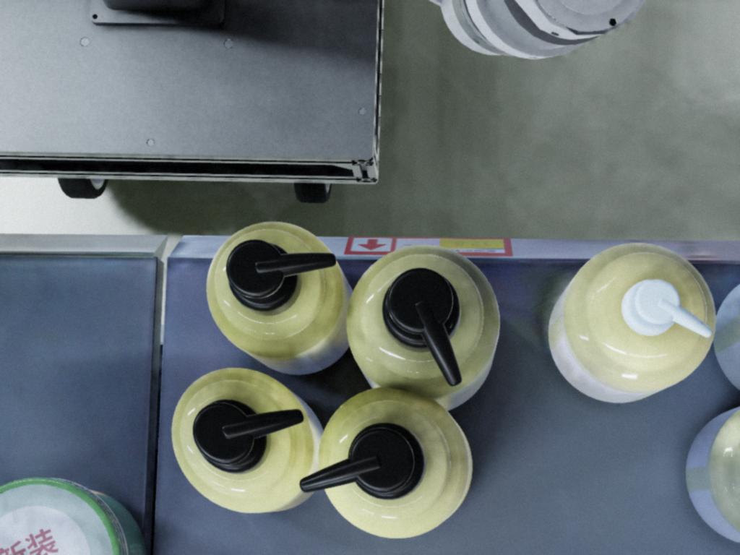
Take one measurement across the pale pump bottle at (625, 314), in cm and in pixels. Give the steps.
Actual span ~ 8.2 cm
Edges: (596, 255), (663, 389)
Span in pixels = sqrt((663 - 596)**2 + (389 - 255)**2) = 150 px
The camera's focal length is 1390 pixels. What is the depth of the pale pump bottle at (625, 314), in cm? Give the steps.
Depth = focal length * actual span / span in pixels = 1390 * 8.2 / 150 = 76.0 cm
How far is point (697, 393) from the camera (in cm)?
86.3
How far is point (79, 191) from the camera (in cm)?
206.4
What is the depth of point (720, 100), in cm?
217.5
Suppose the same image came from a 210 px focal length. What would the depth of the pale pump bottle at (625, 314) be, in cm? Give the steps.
Depth = focal length * actual span / span in pixels = 210 * 8.2 / 150 = 11.5 cm
